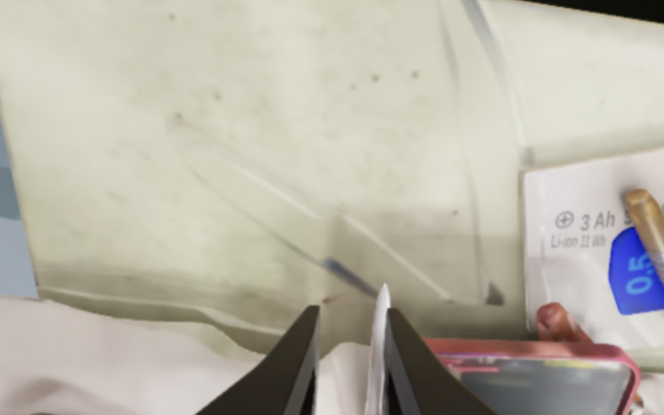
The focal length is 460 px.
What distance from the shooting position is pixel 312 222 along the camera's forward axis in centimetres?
14.8

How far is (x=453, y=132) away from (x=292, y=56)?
5.0 centimetres

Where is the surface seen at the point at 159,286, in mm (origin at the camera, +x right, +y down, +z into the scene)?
(-59, 28, 164)

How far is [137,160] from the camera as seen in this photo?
142mm

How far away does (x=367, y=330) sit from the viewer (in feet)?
0.55

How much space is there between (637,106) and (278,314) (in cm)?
13.0

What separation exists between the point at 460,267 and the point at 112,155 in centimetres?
11.5

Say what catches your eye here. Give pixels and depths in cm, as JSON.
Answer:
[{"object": "white flat battery", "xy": [567, 215], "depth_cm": 13.6}]

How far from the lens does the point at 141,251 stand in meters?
0.16

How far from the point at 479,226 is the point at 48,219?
13.9cm

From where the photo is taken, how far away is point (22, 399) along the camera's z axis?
16.4 cm

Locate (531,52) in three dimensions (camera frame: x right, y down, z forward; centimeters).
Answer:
(5.4, -4.1, 11.9)

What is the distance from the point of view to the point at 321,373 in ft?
0.51

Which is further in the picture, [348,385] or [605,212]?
[348,385]

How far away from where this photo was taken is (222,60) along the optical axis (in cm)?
12.6

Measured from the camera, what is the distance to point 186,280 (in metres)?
0.16
